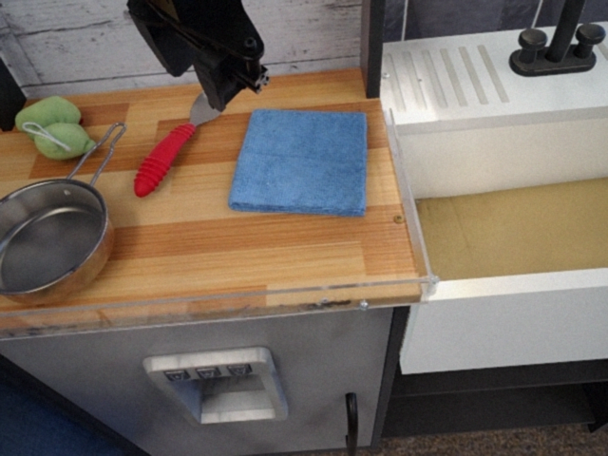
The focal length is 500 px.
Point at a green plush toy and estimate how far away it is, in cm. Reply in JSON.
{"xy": [59, 120], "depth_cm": 42.0}
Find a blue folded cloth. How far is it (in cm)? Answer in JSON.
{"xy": [291, 178], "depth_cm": 38.5}
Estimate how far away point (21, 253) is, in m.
0.366
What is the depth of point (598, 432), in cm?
75.4
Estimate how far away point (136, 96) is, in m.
0.469
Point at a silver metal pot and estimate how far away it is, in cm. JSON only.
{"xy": [63, 223], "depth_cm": 38.0}
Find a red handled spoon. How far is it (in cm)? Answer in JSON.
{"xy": [147, 181], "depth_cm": 38.6}
